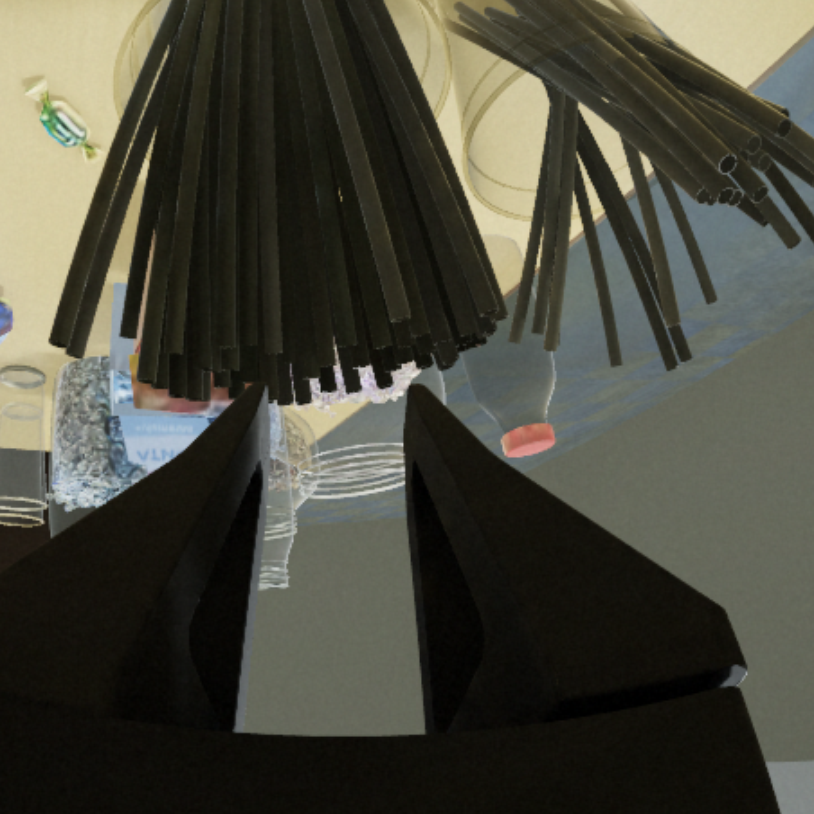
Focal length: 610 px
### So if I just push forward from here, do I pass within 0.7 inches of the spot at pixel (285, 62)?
no

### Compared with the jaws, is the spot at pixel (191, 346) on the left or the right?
The spot at pixel (191, 346)? left.

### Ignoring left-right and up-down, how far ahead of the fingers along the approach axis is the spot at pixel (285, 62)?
5.7 inches along the approach axis.

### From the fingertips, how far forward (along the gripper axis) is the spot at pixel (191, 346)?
Close to 2.7 inches.

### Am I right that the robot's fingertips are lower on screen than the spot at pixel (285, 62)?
Yes.

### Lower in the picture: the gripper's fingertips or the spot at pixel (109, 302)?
In the picture, the gripper's fingertips appear lower than the spot at pixel (109, 302).

